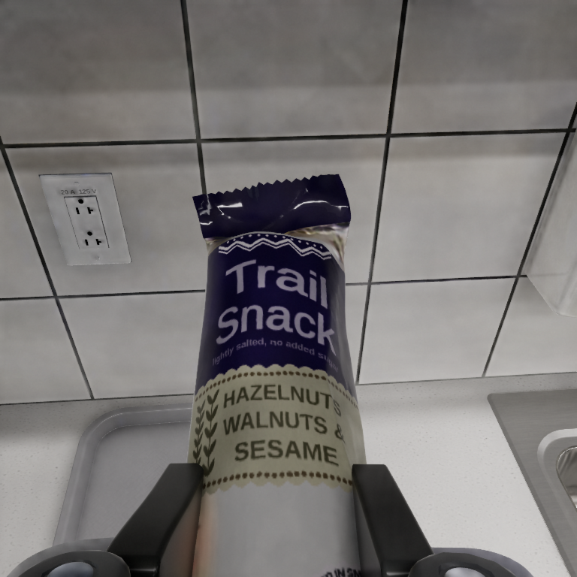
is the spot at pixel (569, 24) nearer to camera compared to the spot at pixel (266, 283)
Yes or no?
no
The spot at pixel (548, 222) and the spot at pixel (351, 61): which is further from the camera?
spot at pixel (548, 222)
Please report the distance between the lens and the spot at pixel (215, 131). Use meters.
0.543
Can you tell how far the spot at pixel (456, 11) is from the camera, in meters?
0.489
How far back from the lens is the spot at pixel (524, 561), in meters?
0.608
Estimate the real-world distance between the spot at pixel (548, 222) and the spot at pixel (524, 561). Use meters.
0.402
